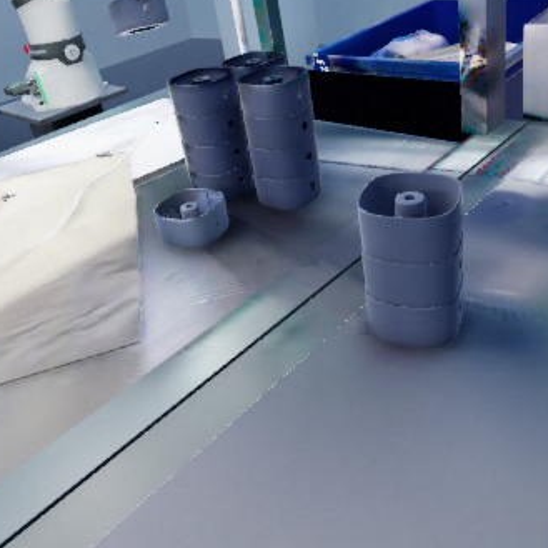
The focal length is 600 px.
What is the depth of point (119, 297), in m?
0.67
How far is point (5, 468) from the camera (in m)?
0.48
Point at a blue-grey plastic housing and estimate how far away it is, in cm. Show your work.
Location: (120, 17)
Opposite edges: (110, 20), (166, 6)
Apparent size = sqrt((166 - 110)^2 + (20 - 6)^2) = 58 px
Actual size ≈ 8.3 cm
Distance from the camera = focal length * actual size / apparent size = 600 * 8.3 / 58 = 85.9 cm
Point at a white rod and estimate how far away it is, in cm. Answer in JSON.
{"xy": [239, 10], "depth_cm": 116.6}
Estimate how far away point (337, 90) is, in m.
1.17
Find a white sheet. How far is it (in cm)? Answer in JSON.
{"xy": [109, 137], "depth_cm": 115.6}
